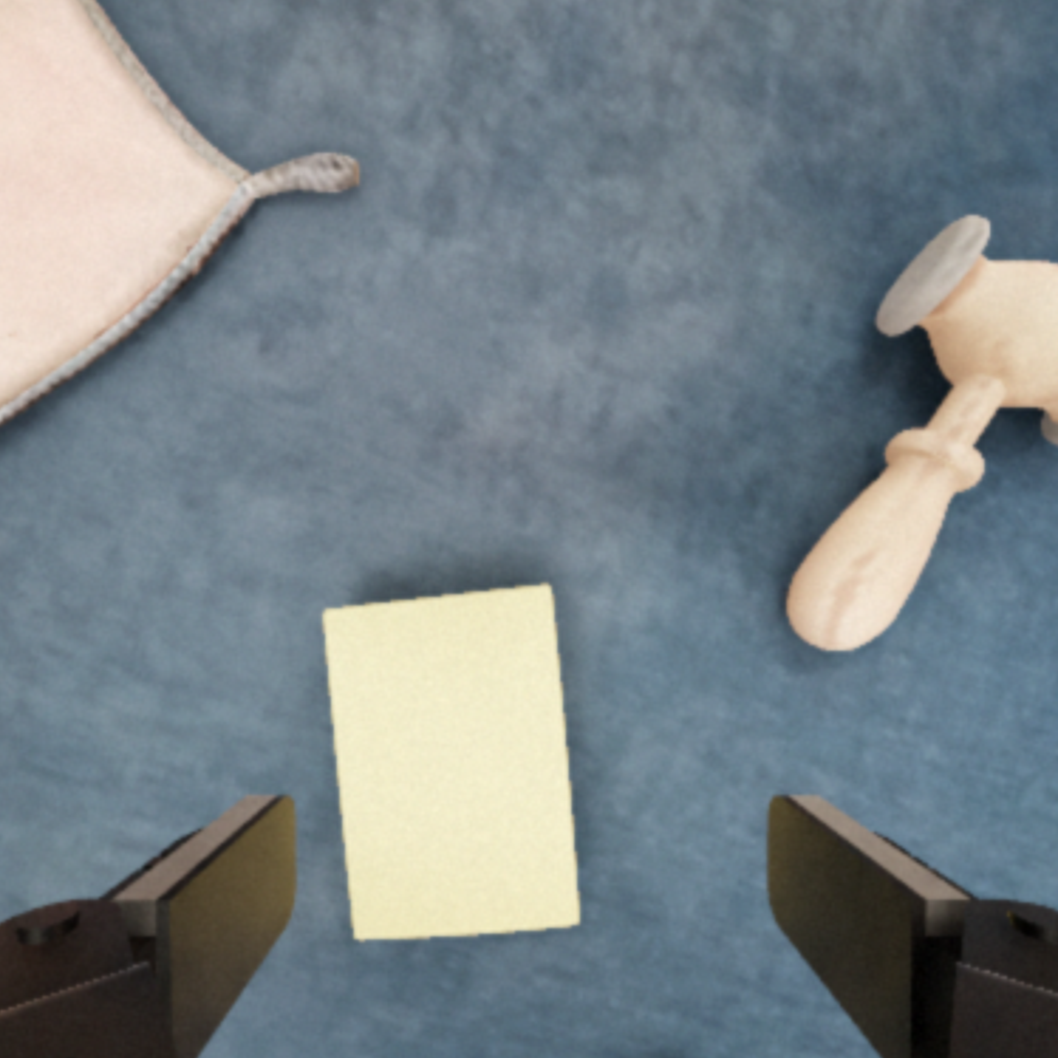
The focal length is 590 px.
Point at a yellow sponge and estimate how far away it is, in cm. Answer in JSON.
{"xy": [493, 742], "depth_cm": 17.2}
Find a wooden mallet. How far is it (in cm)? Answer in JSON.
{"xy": [1016, 309], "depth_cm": 15.9}
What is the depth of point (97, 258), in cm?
18.6
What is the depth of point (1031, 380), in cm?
16.4
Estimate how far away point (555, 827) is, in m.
0.172
